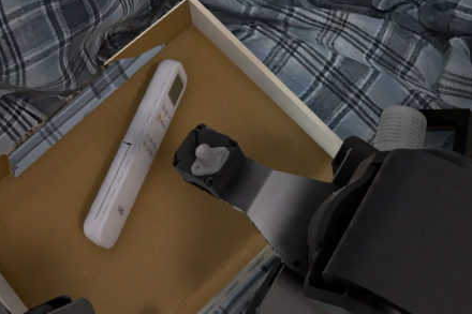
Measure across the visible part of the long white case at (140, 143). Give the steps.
Real size ≈ 14.2 cm
Edge pixels: (95, 243), (178, 61)
Size in pixels = √((178 - 95)² + (243 - 61)²) = 200 px
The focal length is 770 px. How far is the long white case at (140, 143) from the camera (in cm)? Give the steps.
Distance = focal length · real size / size in pixels = 770 · 14.2 / 200 = 54.7 cm
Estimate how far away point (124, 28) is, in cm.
59.7
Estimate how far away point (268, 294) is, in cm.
37.0
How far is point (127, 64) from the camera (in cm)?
59.8
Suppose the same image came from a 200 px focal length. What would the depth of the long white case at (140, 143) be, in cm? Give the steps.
Distance = focal length · real size / size in pixels = 200 · 14.2 / 200 = 14.2 cm
